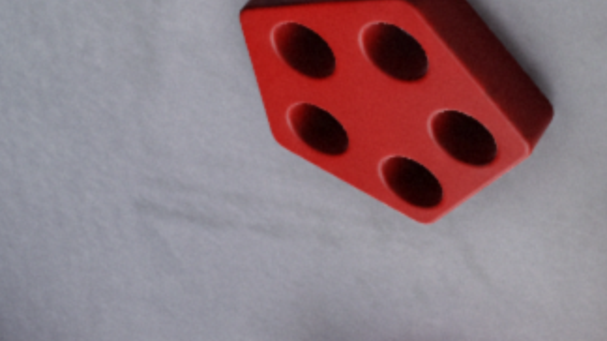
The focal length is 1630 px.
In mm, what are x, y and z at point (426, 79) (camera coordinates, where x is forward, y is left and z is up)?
(264, -20, 15)

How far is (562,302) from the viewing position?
305 mm

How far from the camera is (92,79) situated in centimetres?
33.6

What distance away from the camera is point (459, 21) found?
258 millimetres

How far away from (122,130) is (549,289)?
98 millimetres

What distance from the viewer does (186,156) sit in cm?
33.8

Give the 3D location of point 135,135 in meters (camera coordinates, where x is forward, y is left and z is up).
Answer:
(0.343, 0.035, 0.007)

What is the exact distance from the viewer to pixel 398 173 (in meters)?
0.292

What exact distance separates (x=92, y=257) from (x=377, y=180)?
0.397 ft

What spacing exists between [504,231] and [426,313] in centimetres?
4.0

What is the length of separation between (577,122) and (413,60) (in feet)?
0.095

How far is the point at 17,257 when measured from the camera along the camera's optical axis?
0.413 meters

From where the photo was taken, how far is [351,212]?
321mm

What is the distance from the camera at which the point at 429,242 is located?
0.314 m
